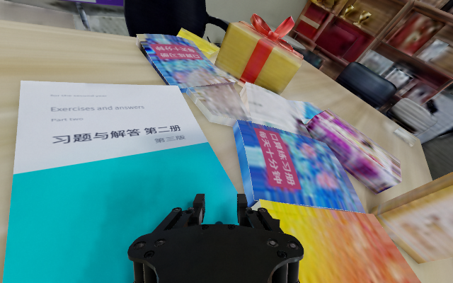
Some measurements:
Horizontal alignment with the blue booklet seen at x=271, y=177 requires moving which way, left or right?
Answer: right
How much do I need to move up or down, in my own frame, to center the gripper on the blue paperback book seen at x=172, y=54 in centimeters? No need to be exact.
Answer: 22 cm up
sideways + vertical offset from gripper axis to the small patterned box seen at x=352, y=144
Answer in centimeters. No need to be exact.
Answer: 27 cm right and 2 cm up
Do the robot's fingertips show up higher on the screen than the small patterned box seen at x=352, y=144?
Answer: no
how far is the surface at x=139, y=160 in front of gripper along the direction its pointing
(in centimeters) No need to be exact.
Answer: approximately 4 cm
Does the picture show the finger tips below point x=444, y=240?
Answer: no
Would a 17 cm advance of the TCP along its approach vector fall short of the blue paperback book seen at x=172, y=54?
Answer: yes
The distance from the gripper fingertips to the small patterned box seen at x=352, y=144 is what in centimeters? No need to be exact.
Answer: approximately 35 cm
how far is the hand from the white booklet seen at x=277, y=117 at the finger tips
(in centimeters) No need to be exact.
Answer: approximately 28 cm
